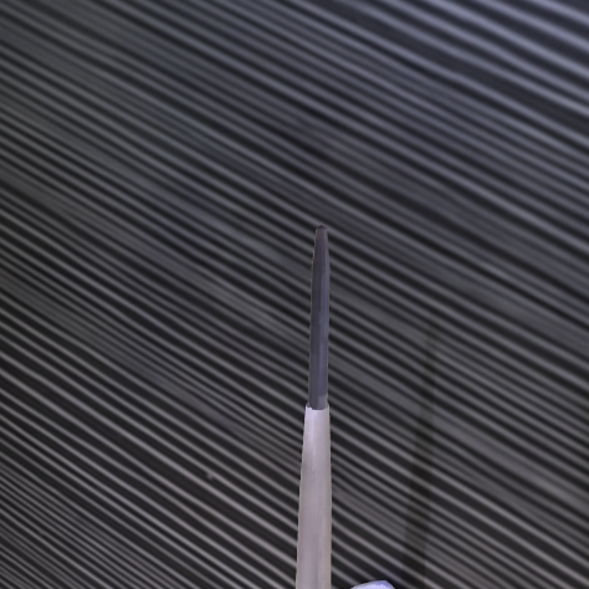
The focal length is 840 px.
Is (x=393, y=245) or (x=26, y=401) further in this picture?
(x=26, y=401)

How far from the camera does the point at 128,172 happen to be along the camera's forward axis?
14.3 cm

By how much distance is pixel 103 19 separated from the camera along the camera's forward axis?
0.451ft

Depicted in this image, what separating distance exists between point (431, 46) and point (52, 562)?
0.416 ft

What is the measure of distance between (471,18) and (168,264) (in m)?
0.064

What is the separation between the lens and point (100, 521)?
16.6 cm

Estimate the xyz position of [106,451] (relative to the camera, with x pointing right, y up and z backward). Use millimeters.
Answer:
(-36, -30, -161)

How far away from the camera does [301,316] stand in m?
0.138

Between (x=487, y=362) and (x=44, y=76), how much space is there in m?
0.089

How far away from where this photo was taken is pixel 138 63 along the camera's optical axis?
0.137 metres

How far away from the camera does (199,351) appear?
5.79 inches

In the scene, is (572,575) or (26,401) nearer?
(572,575)

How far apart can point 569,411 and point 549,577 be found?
2.9 centimetres

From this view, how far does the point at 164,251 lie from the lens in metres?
0.145

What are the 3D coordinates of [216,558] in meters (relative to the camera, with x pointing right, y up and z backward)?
(-0.015, -0.049, -0.157)

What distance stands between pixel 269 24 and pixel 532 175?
4.6 cm

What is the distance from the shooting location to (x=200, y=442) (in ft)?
0.499

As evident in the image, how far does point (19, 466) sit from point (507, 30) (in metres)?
0.124

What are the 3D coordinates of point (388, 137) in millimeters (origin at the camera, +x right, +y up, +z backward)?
(14, 24, -125)

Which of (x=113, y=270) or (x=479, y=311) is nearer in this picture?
(x=479, y=311)

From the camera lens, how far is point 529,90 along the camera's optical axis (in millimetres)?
115
